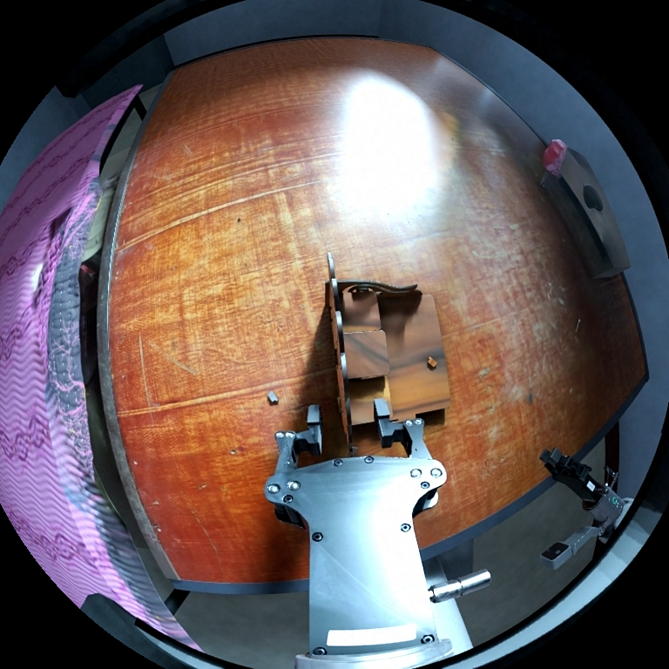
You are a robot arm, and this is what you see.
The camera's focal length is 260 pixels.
Comparing the spot at (376, 316) with the grey box seen at (589, 235), the object at greater depth is the grey box seen at (589, 235).
Between the spot at (120, 345) and the spot at (376, 316), the distance is 46 cm.
The spot at (440, 363) has a depth from the camera of 38 cm.
Of the two, the spot at (120, 345) and the spot at (265, 548), the one nearest the camera is the spot at (265, 548).
The actual distance between the spot at (322, 374) and the grey box seen at (589, 235) is close to 78 cm.
